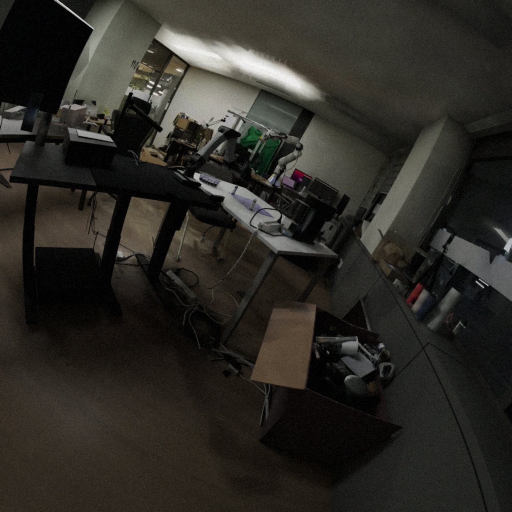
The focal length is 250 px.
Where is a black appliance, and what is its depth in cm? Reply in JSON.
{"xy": [327, 210], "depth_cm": 160.2}
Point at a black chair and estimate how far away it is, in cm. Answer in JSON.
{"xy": [218, 216], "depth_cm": 222.5}
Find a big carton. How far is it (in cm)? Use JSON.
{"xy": [309, 413], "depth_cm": 84.5}
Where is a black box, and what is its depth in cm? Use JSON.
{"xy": [93, 153], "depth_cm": 93.9}
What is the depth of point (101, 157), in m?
0.98
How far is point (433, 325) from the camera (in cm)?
120.3
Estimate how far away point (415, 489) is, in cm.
49.3
